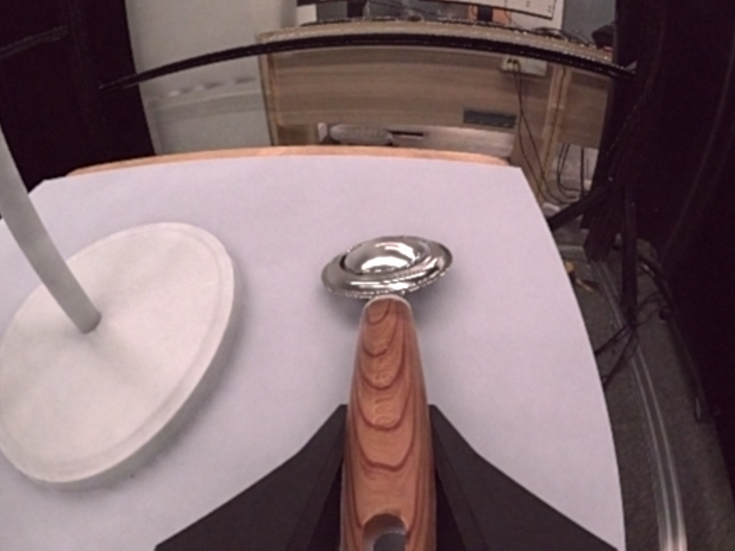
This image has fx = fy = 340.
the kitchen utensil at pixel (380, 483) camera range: 0.066m.
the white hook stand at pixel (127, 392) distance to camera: 0.131m.
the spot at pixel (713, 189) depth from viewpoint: 0.649m.
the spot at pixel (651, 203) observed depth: 1.062m.
